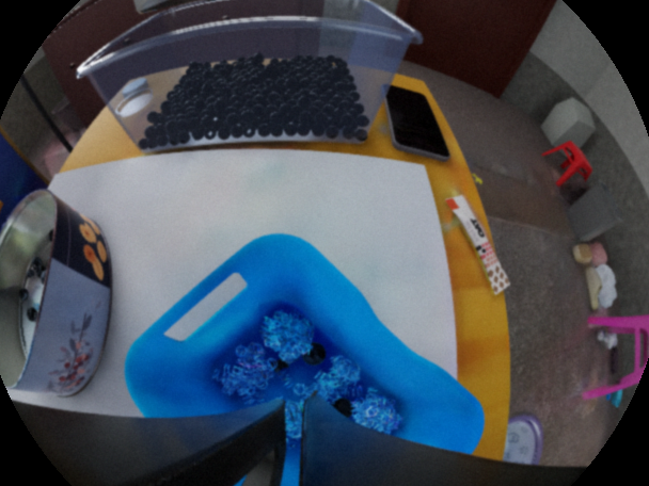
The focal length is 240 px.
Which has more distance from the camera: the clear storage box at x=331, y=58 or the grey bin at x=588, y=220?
the grey bin
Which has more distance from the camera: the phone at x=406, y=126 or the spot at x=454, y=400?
the phone at x=406, y=126
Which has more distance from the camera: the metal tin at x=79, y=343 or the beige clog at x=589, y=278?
the beige clog
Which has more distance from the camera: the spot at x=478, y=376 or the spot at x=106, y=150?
the spot at x=106, y=150
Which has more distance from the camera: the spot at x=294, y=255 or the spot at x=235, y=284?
the spot at x=235, y=284
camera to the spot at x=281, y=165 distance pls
0.209 m
